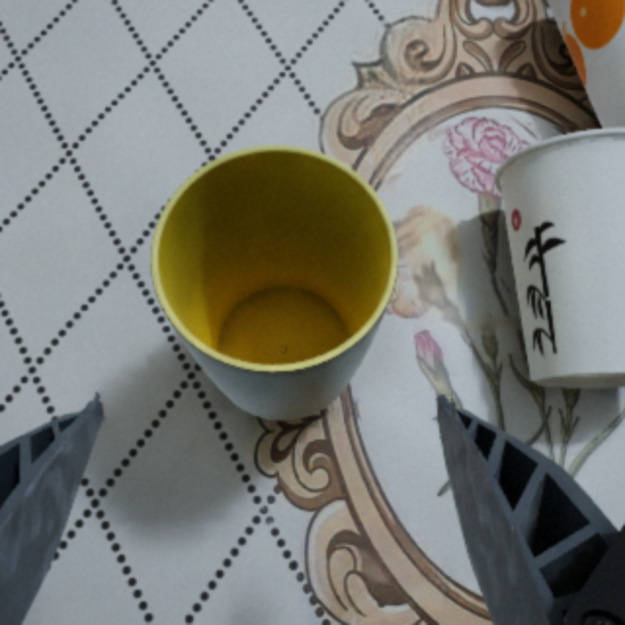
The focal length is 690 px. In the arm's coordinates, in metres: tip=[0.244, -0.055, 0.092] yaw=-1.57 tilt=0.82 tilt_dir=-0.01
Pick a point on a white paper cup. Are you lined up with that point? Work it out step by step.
White paper cup: pixel (610, 229)
Where the gripper would land if lowered straight down: (282, 449)
Error right in the image ≈ 0.120 m
Error up in the image ≈ 0.070 m
Image right, in the arm's axes = (cos(yaw), sin(yaw)) = (cos(-1.57), sin(-1.57)) = (0.001, -1.000)
Image up, in the arm's axes = (-sin(yaw), cos(yaw)) = (1.000, 0.001)
Move = error right × image right + error up × image up = 0.120 × (0.001, -1.000) + 0.070 × (1.000, 0.001) = (0.070, -0.120) m
Goal = tip + move = (0.244, -0.055) + (0.070, -0.120) = (0.314, -0.175) m
Length of the move = √(0.070² + (-0.120)²) = 0.139 m
Lined up (within 0.02 m)? 0.139 ≥ 0.02, so no
